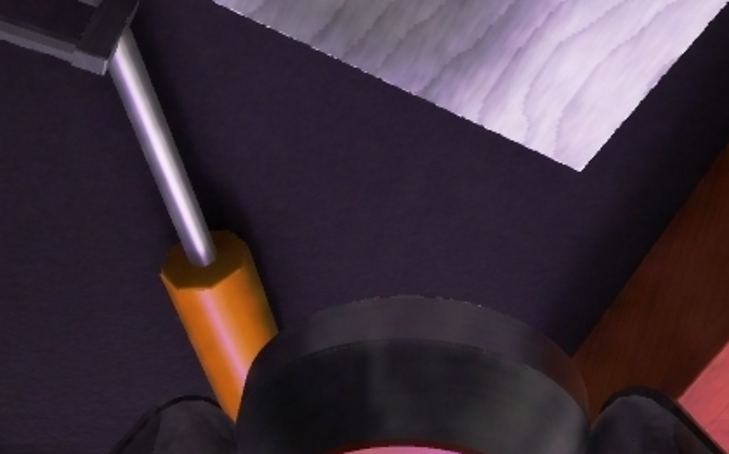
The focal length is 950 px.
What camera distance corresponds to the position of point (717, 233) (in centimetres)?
19.4

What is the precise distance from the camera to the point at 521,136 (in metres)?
0.142

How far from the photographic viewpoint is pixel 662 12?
12.4 cm

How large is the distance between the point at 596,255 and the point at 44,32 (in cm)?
13.3

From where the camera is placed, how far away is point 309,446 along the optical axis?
0.350ft

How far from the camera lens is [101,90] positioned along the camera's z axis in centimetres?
20.8

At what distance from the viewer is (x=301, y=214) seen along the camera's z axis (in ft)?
0.749

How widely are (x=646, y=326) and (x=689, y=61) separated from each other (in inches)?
2.55

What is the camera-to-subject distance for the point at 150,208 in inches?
9.13

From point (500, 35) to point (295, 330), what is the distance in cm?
5.0

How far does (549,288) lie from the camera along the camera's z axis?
239mm

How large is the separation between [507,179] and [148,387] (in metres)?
0.129

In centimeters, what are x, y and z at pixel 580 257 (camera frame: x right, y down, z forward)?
(5.3, 0.8, 23.0)

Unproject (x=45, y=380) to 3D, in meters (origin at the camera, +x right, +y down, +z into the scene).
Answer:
(-0.089, 0.043, 0.284)

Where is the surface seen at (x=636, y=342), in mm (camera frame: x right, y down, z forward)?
(64, 27, 220)

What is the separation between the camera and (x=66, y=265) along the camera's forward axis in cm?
24.9

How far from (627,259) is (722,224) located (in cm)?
3.8

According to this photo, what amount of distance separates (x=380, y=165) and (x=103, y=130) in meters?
0.061
